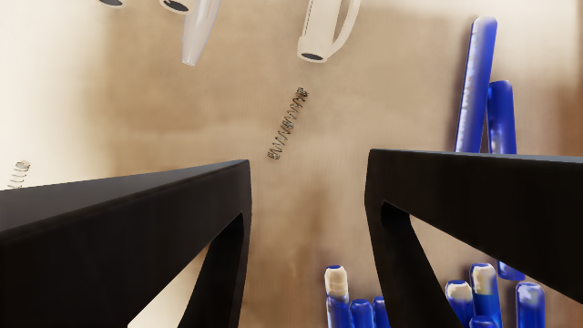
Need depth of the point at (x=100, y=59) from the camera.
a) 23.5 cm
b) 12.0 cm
b) 12.0 cm
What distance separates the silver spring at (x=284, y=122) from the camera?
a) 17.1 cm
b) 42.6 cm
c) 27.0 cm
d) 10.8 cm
d) 10.8 cm
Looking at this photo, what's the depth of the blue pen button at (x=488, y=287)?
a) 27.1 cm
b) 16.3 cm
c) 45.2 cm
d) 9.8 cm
d) 9.8 cm
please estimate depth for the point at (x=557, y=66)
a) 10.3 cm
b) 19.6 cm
a) 10.3 cm
